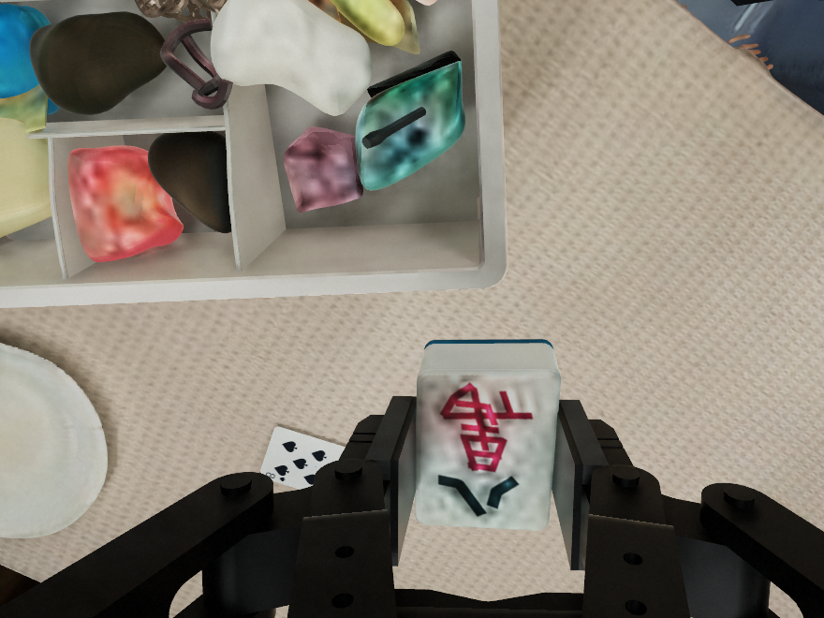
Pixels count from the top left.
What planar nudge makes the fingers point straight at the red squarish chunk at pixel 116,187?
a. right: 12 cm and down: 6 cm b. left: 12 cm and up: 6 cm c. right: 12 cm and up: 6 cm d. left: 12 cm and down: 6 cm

b

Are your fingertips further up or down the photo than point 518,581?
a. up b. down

a

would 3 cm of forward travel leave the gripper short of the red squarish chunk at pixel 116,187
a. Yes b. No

a

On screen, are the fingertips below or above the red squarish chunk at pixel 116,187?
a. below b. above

a

